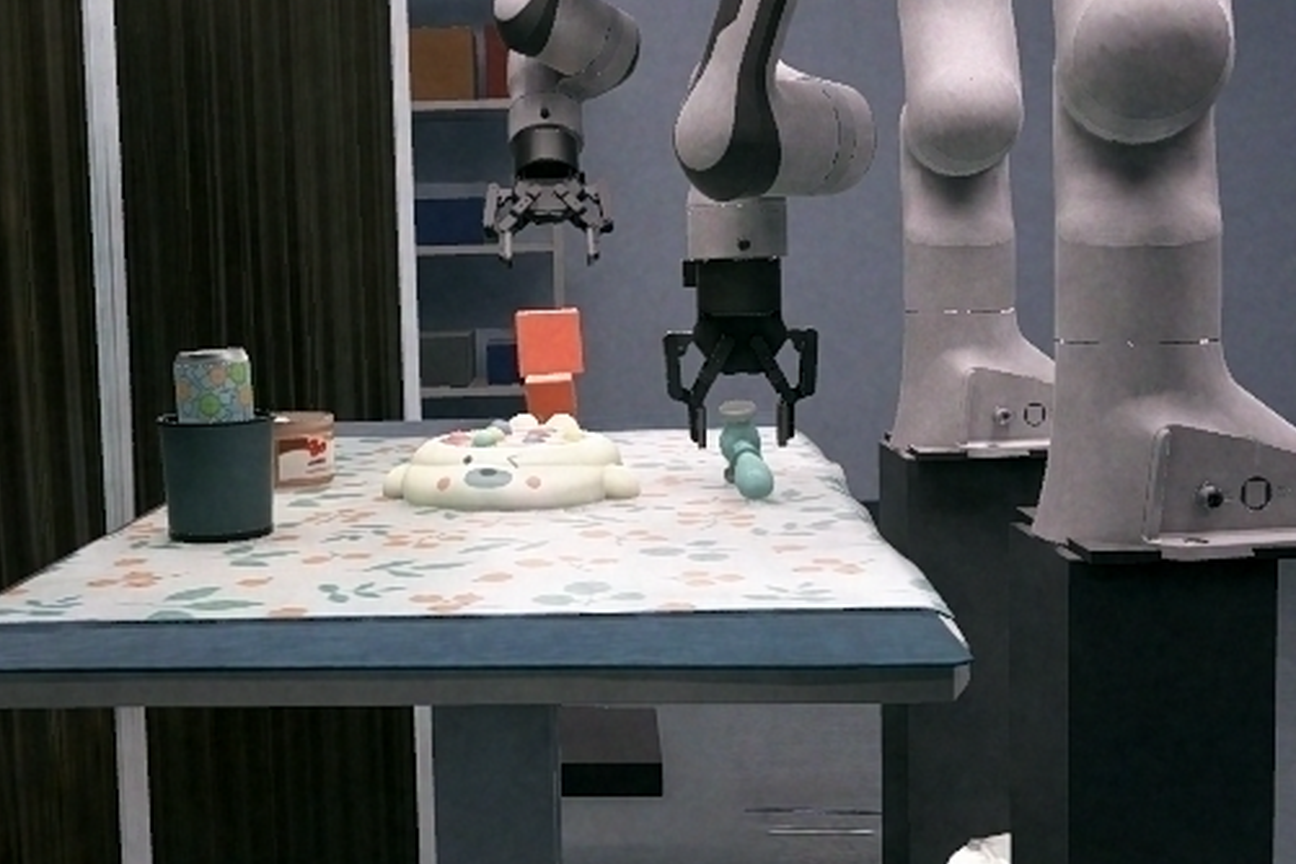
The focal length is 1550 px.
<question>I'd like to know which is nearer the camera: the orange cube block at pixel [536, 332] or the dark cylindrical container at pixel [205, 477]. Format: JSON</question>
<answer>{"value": "dark cylindrical container"}</answer>
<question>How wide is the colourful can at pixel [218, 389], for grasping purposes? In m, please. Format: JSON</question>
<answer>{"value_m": 0.06}</answer>
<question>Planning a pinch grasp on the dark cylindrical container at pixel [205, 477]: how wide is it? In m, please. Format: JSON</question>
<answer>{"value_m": 0.08}</answer>
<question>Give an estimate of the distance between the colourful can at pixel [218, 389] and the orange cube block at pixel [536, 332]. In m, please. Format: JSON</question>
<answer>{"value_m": 0.53}</answer>
